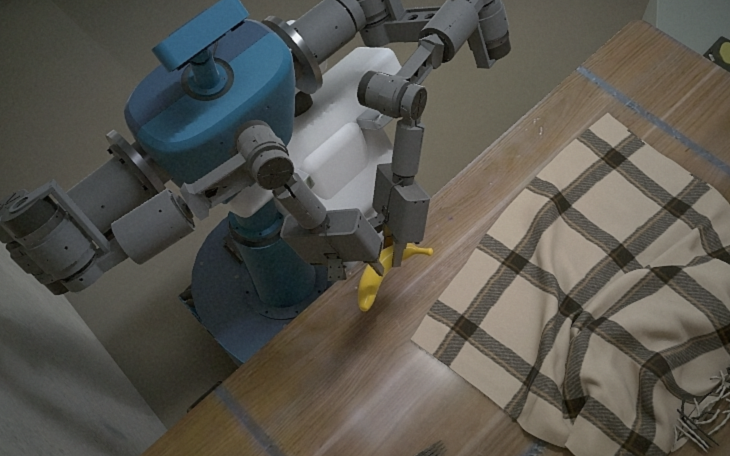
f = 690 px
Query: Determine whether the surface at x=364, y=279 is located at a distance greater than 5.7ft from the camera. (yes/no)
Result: No.
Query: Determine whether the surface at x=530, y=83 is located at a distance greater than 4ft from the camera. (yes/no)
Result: Yes.
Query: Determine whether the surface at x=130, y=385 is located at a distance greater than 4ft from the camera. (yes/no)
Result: Yes.
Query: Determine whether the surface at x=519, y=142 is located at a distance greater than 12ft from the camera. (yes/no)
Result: No.
